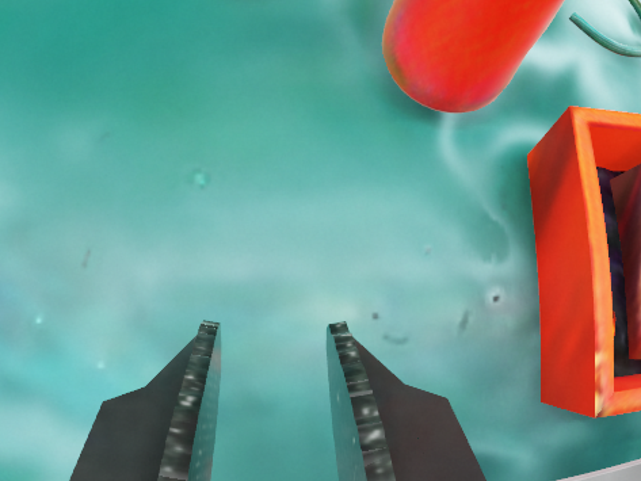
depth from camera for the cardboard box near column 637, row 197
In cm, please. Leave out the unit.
22.4
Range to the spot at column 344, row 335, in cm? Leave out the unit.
8.7
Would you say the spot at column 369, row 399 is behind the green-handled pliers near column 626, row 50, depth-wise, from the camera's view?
no
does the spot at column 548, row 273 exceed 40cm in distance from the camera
no
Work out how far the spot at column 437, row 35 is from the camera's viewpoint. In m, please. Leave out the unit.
0.208
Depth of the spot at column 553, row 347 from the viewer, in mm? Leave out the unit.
227
